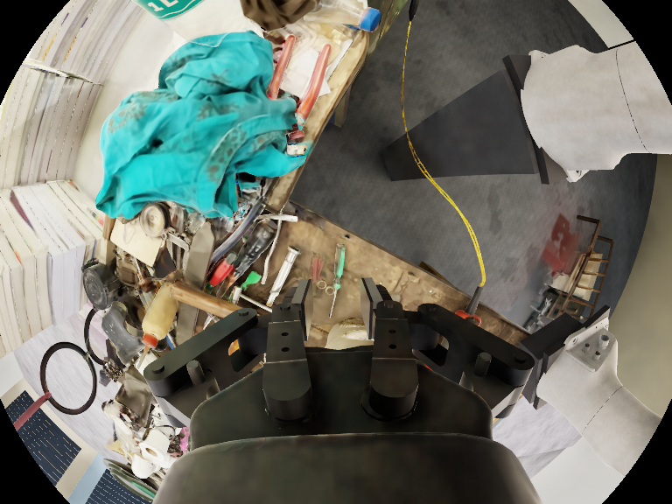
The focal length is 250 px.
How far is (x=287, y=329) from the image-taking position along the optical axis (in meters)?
0.085

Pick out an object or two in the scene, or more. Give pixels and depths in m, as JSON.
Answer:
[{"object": "green screwdriver", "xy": [338, 258], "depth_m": 0.333}, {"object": "steel pin", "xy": [297, 251], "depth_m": 0.326}, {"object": "teal cloth", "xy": [183, 122], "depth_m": 0.188}, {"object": "wooden handled hammer", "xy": [185, 290], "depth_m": 0.282}]

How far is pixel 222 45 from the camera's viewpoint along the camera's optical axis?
18.1 centimetres

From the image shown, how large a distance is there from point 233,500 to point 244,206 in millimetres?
321

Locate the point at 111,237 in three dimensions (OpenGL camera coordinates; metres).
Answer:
(-0.365, 0.024, -0.296)

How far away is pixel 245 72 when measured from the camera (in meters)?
0.199

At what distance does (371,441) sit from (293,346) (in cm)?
5.5

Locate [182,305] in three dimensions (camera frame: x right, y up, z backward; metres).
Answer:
(-0.226, -0.079, -0.319)

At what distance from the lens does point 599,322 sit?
286mm

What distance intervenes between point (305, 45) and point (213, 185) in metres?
0.210

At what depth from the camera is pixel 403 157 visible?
76.0cm

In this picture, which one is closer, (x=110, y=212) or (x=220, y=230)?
(x=110, y=212)

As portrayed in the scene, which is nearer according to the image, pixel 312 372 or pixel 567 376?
pixel 312 372

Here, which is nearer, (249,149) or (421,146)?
(249,149)

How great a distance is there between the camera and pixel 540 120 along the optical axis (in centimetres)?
19.5

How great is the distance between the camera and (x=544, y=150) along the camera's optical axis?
8.55 inches

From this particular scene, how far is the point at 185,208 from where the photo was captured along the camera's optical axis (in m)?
0.281
